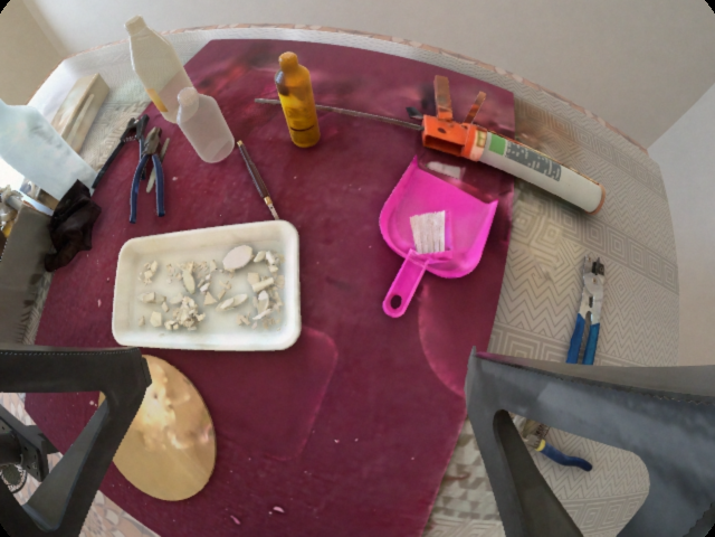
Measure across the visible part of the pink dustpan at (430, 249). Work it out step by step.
Real size ≈ 12.3 cm
Edge pixels: (379, 223), (471, 271)
Size in pixels = √((471 - 379)² + (271 - 223)²) = 104 px
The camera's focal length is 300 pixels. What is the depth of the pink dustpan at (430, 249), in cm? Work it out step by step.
Depth = focal length · real size / size in pixels = 300 · 12.3 / 104 = 35.5 cm
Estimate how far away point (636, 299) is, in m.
0.355
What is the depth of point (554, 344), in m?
0.338
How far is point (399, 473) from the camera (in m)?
0.293
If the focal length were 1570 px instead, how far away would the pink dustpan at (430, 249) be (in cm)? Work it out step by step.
Depth = focal length · real size / size in pixels = 1570 · 12.3 / 104 = 185.7 cm
